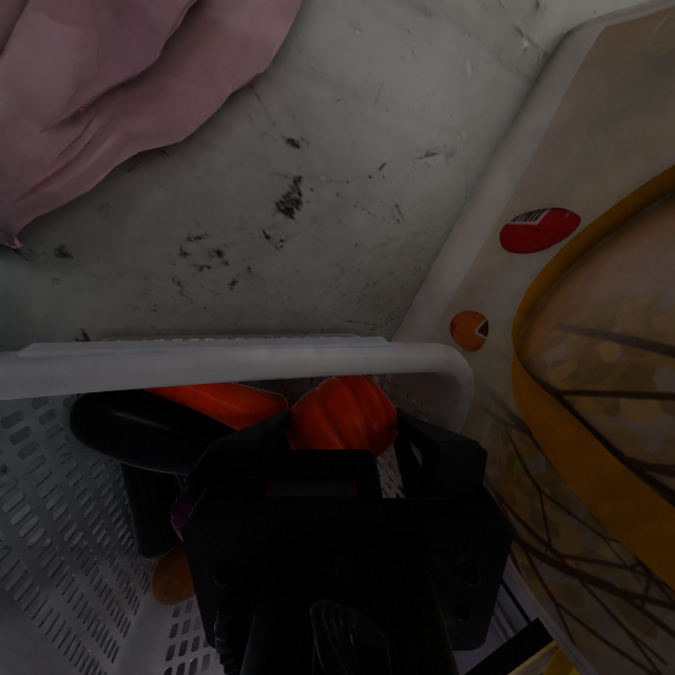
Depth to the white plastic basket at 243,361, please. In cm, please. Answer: 9.7 centimetres.
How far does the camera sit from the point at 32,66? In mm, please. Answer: 96 millimetres.
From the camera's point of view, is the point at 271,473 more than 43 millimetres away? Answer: Yes.
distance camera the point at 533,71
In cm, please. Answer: 17.9 centimetres.
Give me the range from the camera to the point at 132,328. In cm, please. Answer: 17.6 centimetres.
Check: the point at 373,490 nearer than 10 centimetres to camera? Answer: Yes.
